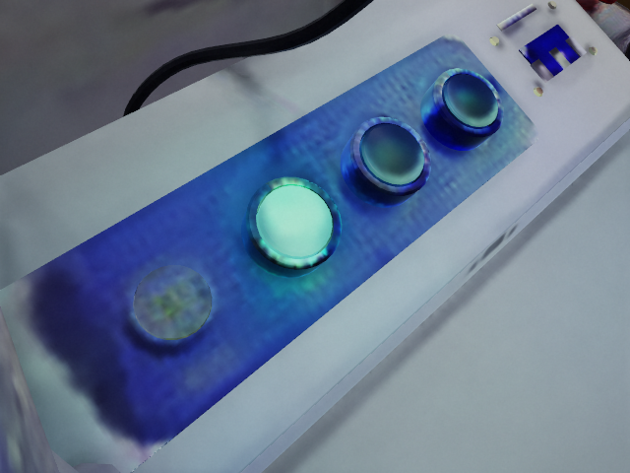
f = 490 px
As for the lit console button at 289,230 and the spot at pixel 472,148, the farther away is the spot at pixel 472,148.
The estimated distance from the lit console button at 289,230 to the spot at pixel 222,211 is 2.7 cm.
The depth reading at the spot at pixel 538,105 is 23.5 cm.
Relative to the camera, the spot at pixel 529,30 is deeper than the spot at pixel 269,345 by 8.9 cm.
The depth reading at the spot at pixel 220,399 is 15.3 cm.
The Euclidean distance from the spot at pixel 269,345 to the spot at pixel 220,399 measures 2.3 cm.
